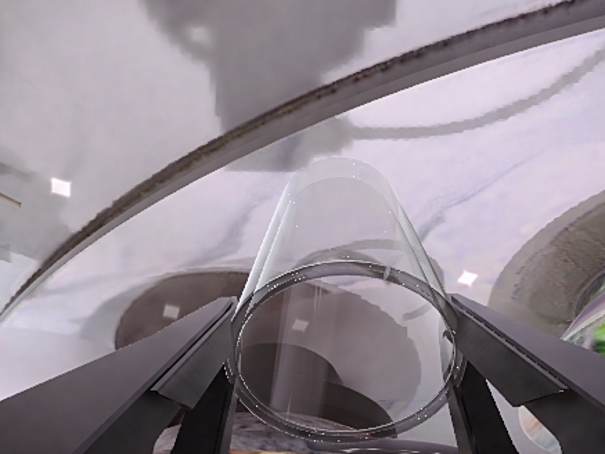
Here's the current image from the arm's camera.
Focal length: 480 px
I'd like the distance from the camera to the clear glass located at (316, 363). Report lengths in cm.
I'd say 13.7 centimetres.

Distance of the spot at pixel (526, 274) from the lens? Report lengths in cm.
The camera is 31.5 centimetres from the spot at pixel (526, 274).

Depth estimate for the spot at pixel (386, 173), please. Report lengths in cm.
Maybe 26.3 centimetres.

What's the range from the camera to the spot at pixel (522, 367)? Report lengths in cm.
Roughly 7.2 centimetres.

